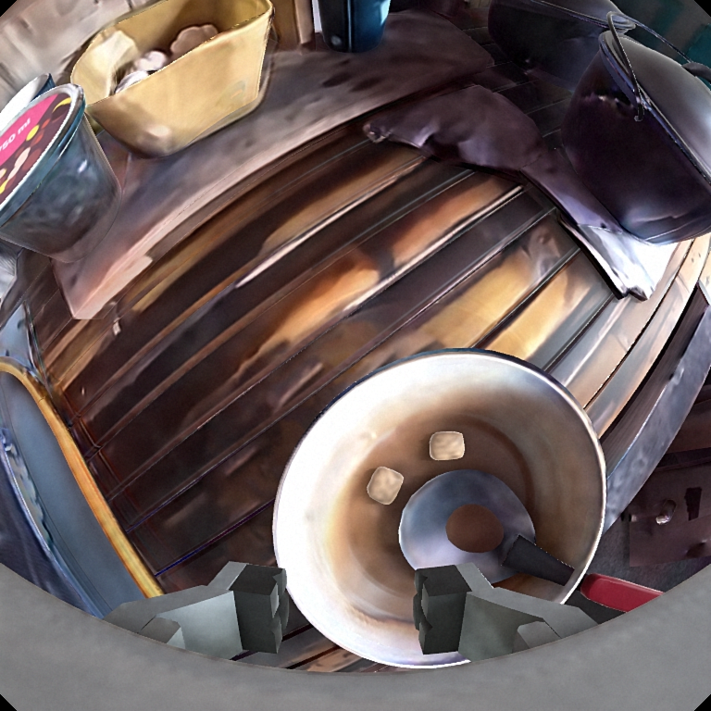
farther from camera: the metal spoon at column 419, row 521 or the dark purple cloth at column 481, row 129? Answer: The dark purple cloth lies farther out.
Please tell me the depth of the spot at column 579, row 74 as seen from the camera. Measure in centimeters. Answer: Estimated at 23.7 cm.
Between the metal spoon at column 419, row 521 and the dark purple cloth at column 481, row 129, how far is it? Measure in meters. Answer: My estimate is 0.310 m.
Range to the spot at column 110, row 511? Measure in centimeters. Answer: Roughly 18.3 cm.
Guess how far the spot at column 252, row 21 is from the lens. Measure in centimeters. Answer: That's 12.8 cm.
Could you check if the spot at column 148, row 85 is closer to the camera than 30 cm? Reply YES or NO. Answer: YES
